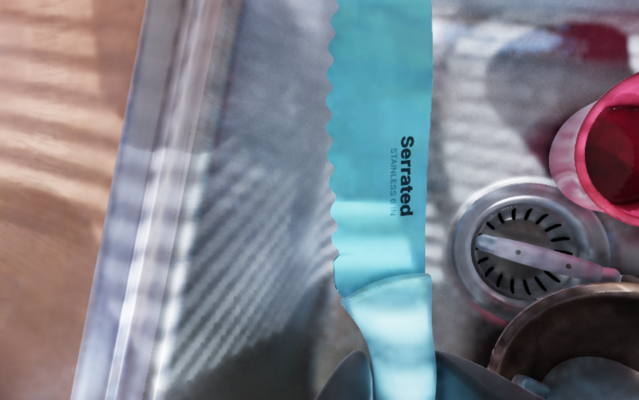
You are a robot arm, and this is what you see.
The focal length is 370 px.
closer to camera (the point at x=180, y=316 vs the sink drain strainer at pixel x=463, y=268): point at x=180, y=316
depth margin the point at x=30, y=147 over the blue knife at pixel x=393, y=251 (cm): 5.7
farther from lens, the point at x=94, y=58 or the utensil at pixel x=548, y=257: utensil at pixel x=548, y=257
the utensil at pixel x=548, y=257 to the sink drain strainer at pixel x=463, y=268 dist (cm): 6.3
